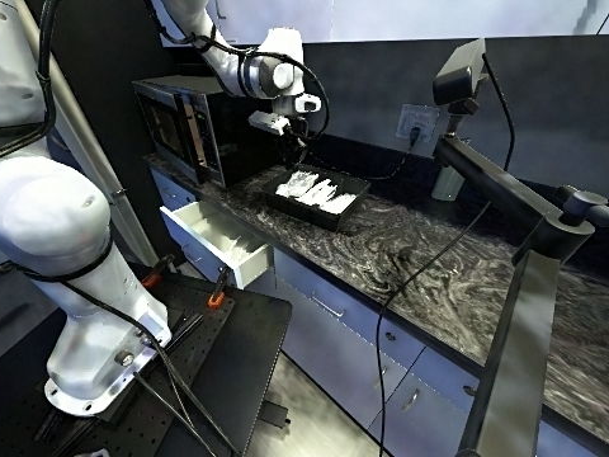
distance between the point at (407, 438) and the white utensils seen at (292, 191)	87.9 centimeters
the white utensils seen at (292, 191) or the point at (467, 438) farther away	The white utensils seen at (292, 191)
the point at (88, 64) depth from viewpoint	91.5 centimeters
camera-to-point at (207, 43) distance	47.5 centimeters
